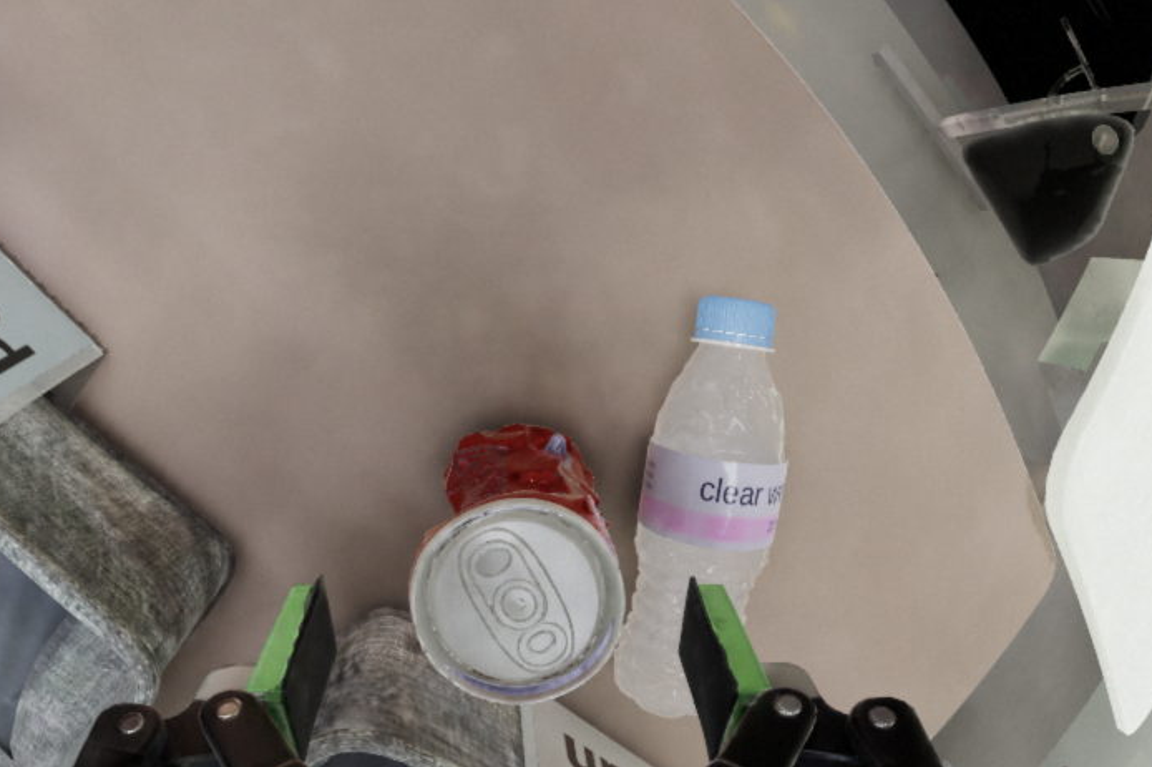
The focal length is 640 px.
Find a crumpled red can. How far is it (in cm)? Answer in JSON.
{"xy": [527, 575], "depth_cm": 14.4}
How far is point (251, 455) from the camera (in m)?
0.237
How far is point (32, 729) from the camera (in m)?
0.243
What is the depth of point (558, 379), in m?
0.249
